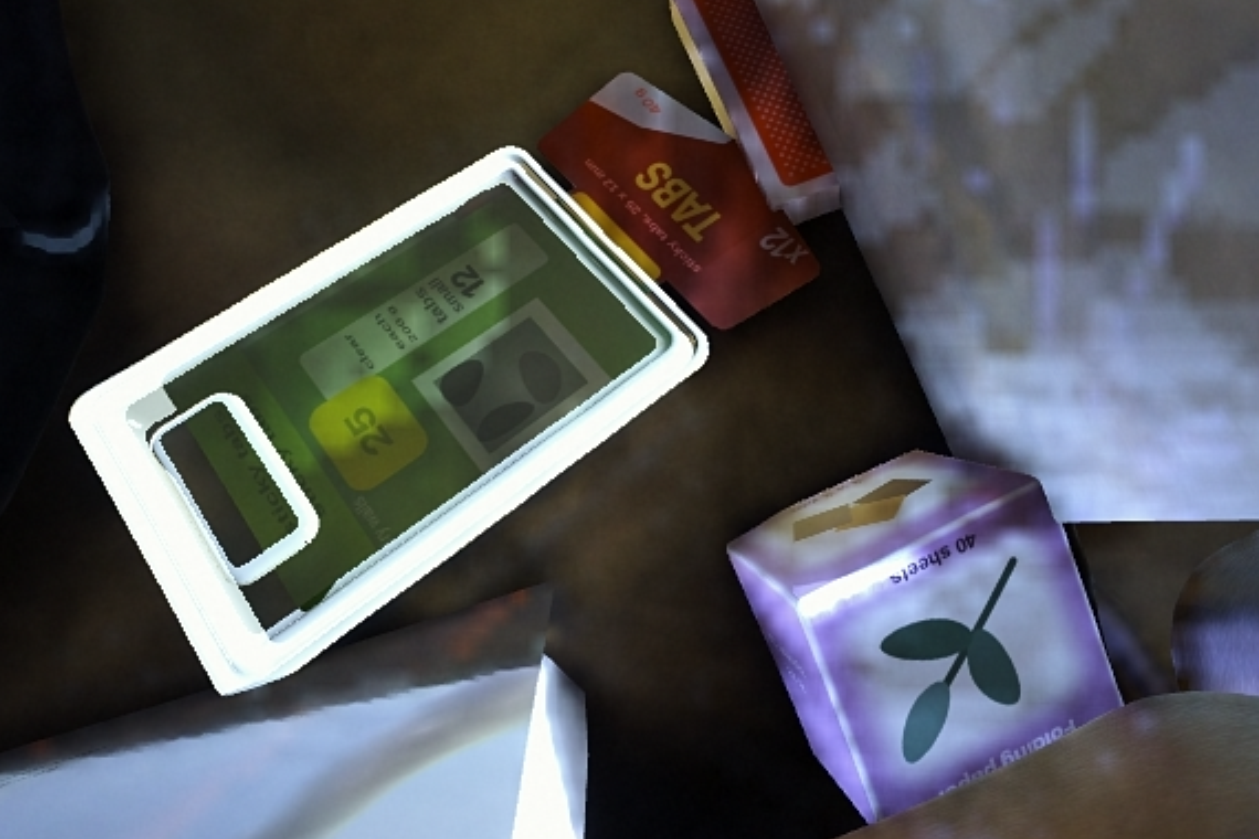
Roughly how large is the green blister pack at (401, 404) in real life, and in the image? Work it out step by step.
True size ≈ 18.8 cm
Edges: (146, 557), (761, 191)
Apparent size = √((761 - 146)² + (557 - 191)²) = 716 px
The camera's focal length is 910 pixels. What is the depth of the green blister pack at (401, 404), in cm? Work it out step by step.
Depth = focal length · true size / apparent size = 910 · 18.8 / 716 = 23.9 cm
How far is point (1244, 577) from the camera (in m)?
0.199
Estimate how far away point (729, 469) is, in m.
0.246
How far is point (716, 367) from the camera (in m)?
0.261
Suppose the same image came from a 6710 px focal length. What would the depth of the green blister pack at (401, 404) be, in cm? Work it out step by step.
Depth = focal length · true size / apparent size = 6710 · 18.8 / 716 = 176.2 cm
